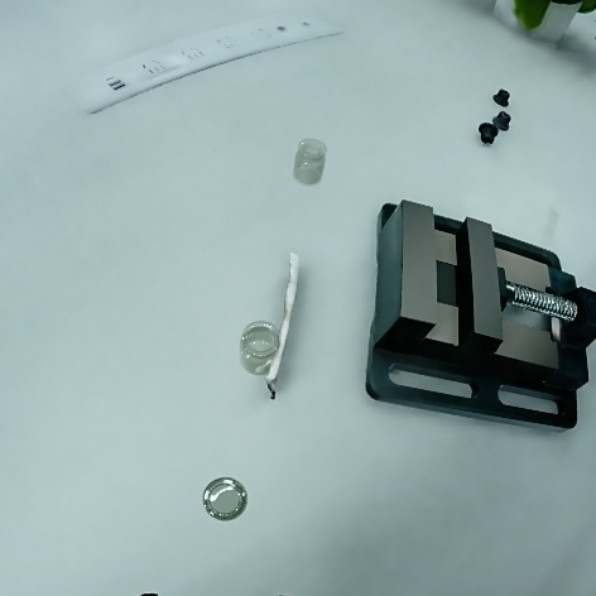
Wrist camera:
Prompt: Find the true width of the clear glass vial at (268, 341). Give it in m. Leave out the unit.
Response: 0.018

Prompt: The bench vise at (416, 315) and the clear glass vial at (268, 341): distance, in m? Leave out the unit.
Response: 0.082

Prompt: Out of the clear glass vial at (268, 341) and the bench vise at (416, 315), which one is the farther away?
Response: clear glass vial

